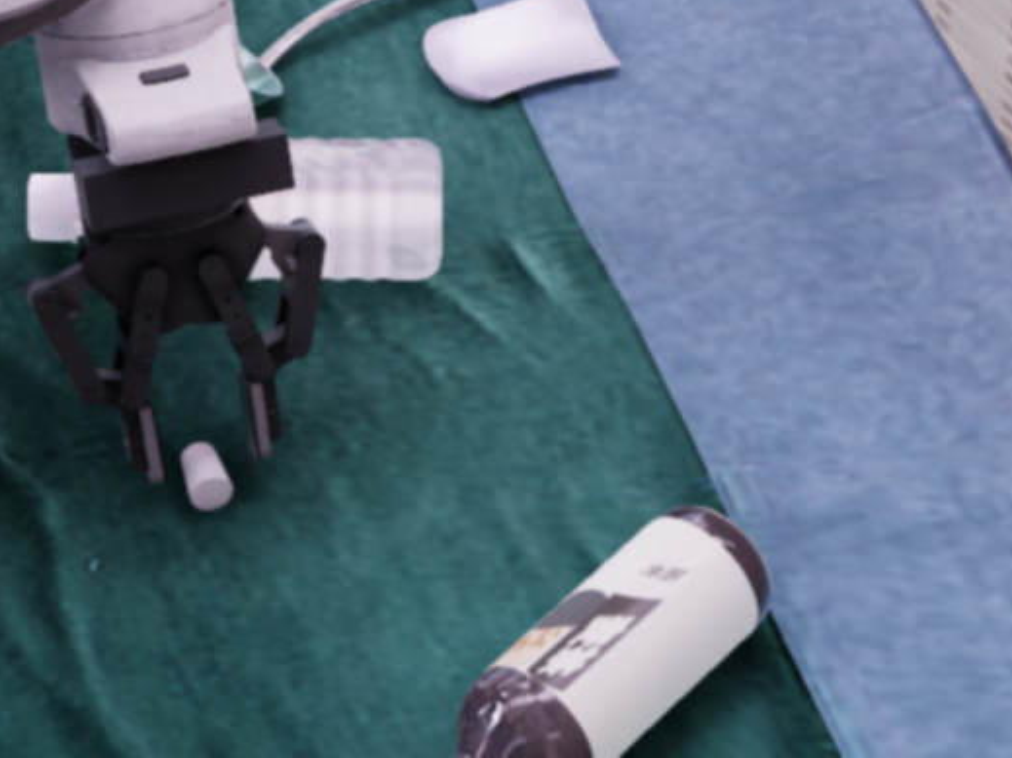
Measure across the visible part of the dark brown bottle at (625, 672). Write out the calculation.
Physical span: about 6.5 cm
Endpoints: (562, 602), (663, 714)
Apparent span = sqrt((663 - 562)^2 + (714 - 602)^2) = 151 px
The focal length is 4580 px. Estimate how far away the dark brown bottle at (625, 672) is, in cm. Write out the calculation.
Depth = focal length * physical span / apparent span = 4580 * 6.5 / 151 = 197.2 cm
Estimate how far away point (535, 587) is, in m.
2.058
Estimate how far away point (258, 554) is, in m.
2.069
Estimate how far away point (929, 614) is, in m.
2.051
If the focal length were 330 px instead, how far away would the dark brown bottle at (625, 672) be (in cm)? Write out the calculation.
Depth = focal length * physical span / apparent span = 330 * 6.5 / 151 = 14.2 cm
